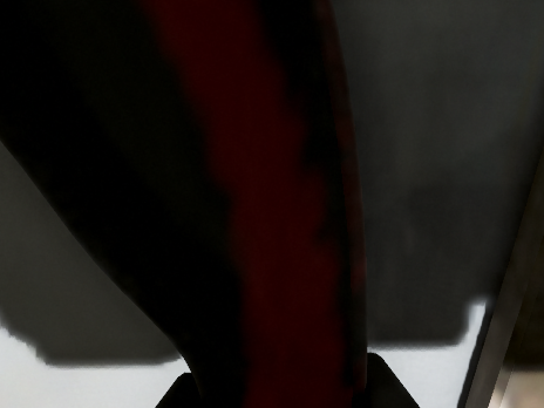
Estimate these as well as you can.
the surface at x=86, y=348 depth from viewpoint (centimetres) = 13.2
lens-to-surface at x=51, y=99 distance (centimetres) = 7.7
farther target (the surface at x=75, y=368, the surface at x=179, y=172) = surface at x=75, y=368
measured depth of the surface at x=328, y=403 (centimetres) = 9.6
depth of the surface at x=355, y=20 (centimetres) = 10.4
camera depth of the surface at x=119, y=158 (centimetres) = 8.0
